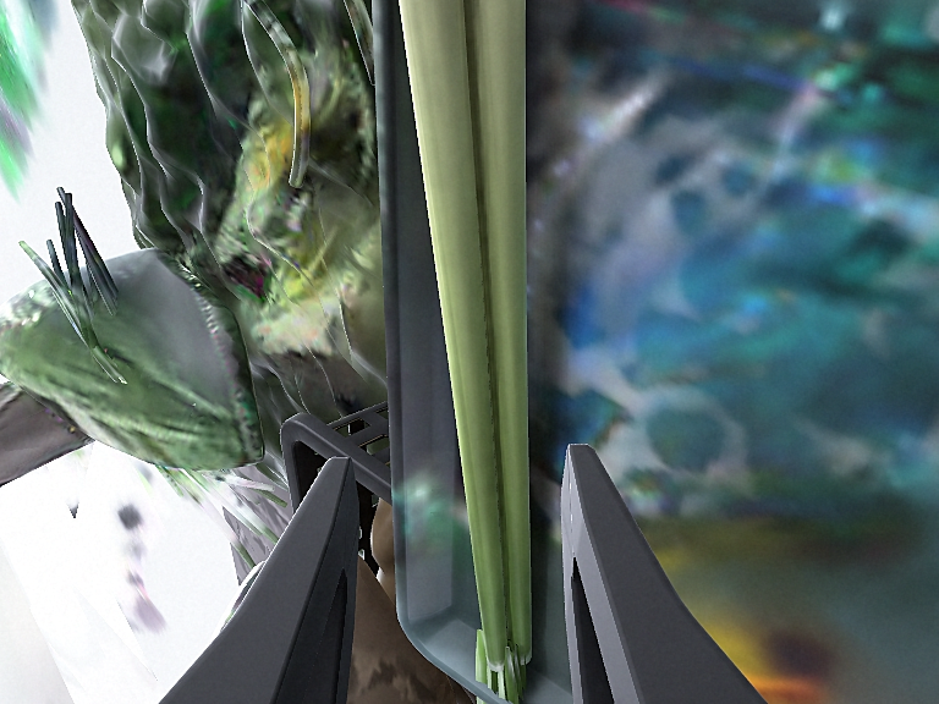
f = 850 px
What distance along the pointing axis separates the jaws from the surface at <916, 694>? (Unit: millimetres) The surface at <916, 694>: 7 millimetres.
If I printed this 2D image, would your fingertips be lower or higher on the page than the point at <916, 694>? In the 2D image, the fingertips appear higher than the point at <916, 694>.
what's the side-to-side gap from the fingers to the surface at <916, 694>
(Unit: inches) It's 4.1 inches right.
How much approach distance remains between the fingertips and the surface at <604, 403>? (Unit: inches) I'd say 2.7 inches.
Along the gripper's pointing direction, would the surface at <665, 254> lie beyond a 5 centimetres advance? Yes.
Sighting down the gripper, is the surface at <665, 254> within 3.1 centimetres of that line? No.
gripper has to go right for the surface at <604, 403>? Yes.
